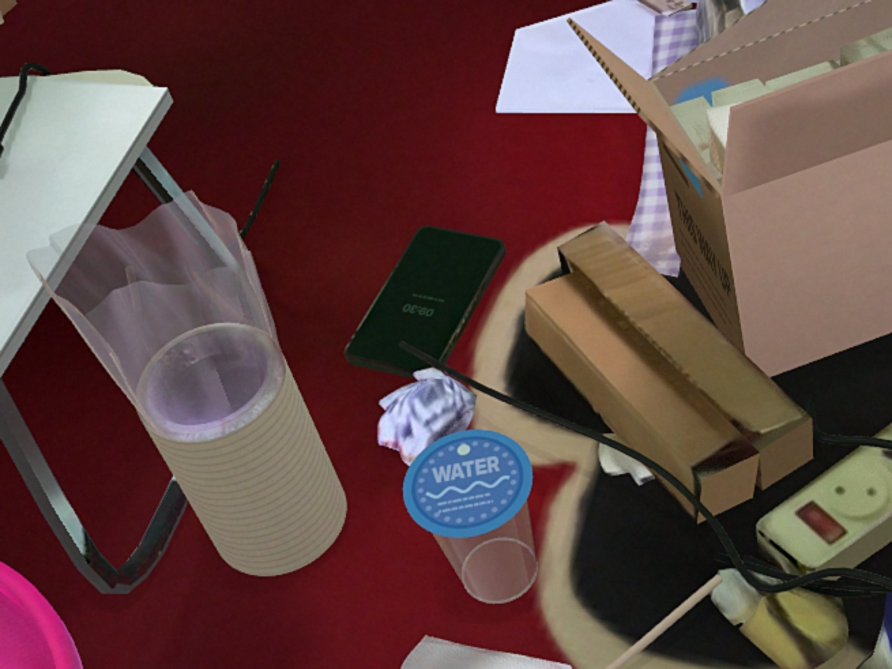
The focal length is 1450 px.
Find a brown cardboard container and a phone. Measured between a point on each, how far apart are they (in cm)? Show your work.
Brown cardboard container: pixel (708, 447), depth ≈ 93.0 cm
Phone: pixel (466, 267), depth ≈ 112.9 cm
Gap across the image ≈ 21.1 cm
Depth gap = 112.9 - 93.0 = 19.9 cm
Distance = sqrt(gap across the image^2 + depth gap^2) = sqrt(21.1^2 + 19.9^2) = 29.0 cm
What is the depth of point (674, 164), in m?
0.98
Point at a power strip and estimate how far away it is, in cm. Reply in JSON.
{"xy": [889, 480], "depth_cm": 91.0}
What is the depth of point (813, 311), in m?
0.98
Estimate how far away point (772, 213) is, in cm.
90.6
